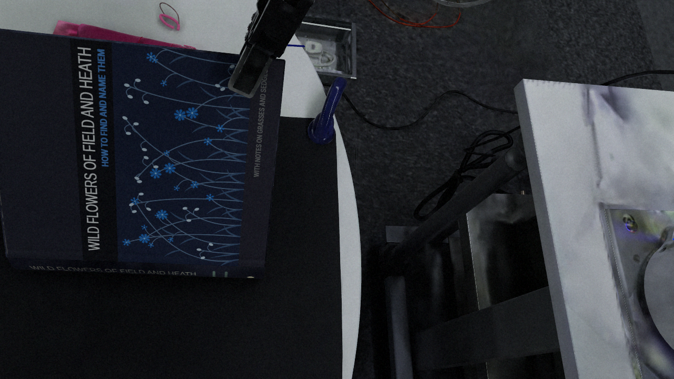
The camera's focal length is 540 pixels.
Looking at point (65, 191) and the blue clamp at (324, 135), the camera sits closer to point (65, 191).
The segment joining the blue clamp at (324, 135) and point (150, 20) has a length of 26.2 cm.
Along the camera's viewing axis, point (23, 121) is 44.7 cm out.
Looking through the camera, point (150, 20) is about 67.5 cm away.
